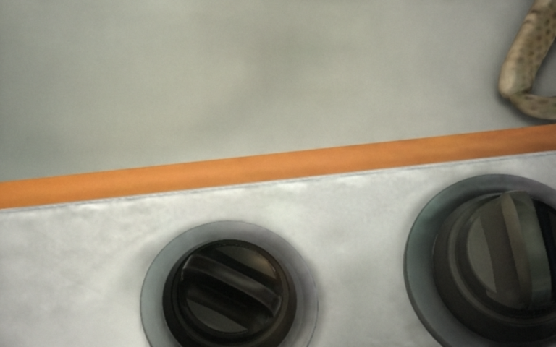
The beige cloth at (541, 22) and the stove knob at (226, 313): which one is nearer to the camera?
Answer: The stove knob
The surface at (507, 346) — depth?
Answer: Approx. 30.5 centimetres
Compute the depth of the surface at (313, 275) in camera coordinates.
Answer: Approx. 31.3 centimetres
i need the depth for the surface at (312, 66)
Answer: Approx. 102.6 centimetres
